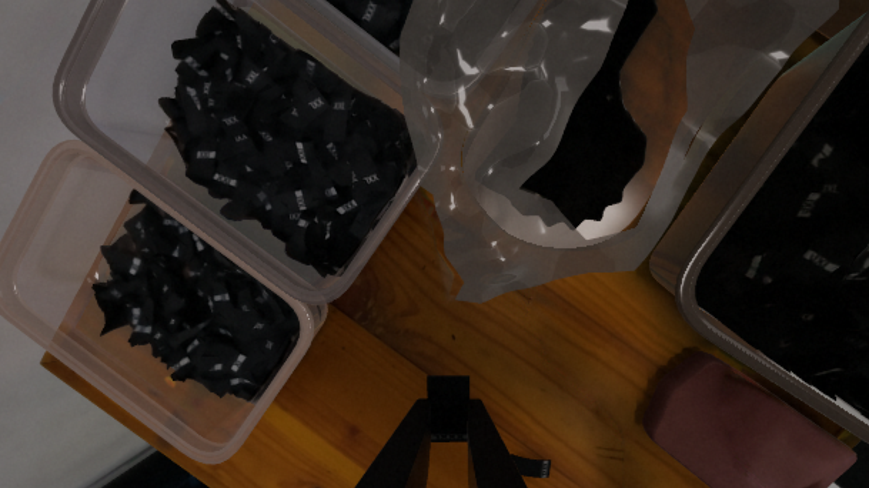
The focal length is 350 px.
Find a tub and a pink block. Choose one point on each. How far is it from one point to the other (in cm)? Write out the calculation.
Tub: pixel (37, 267), depth ≈ 22.0 cm
Pink block: pixel (709, 430), depth ≈ 20.1 cm
Difference across the image ≈ 41.8 cm
Depth difference = 22.0 - 20.1 = 1.9 cm
Straight-line distance = √(difference across the image² + depth difference²) = √(41.8² + 1.9²) = 41.8 cm
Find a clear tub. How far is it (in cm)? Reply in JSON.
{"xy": [677, 260], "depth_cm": 16.7}
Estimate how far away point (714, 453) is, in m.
0.204
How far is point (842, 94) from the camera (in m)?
0.152
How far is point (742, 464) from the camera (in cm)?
20.5
